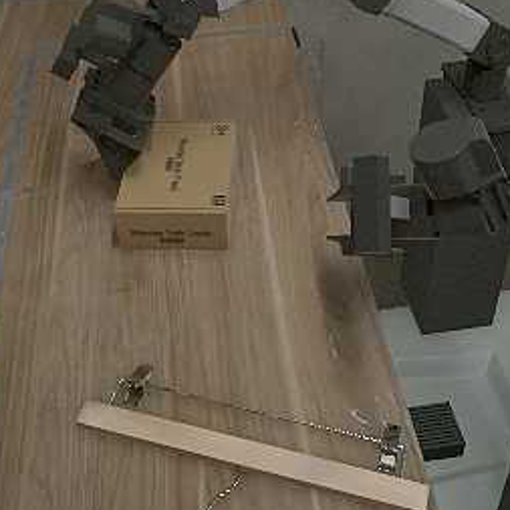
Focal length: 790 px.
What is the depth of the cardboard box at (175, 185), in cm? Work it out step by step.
Real size ≈ 14.7 cm
Edges: (120, 185), (233, 185)
Size in pixels = 233 - 120 = 113 px
Distance = focal length * real size / size in pixels = 790 * 14.7 / 113 = 102.8 cm
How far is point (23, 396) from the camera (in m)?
0.848
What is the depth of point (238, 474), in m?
0.756
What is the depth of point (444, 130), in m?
0.727
